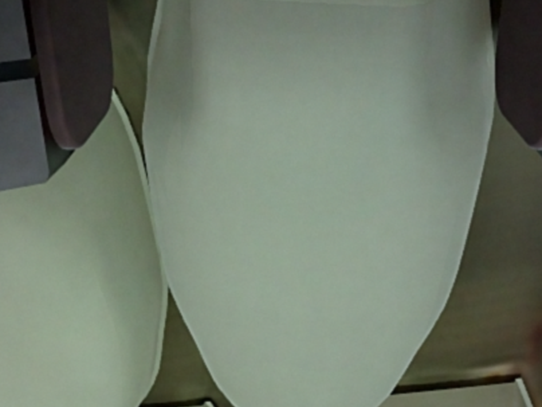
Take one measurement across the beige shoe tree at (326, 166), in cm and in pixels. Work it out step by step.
Real size: about 6.7 cm
Edges: (146, 166), (482, 166)
Apparent size = 482 - 146 = 336 px
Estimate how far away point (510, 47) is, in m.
0.132
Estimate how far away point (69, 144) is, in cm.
12.1
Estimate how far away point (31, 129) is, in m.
0.114
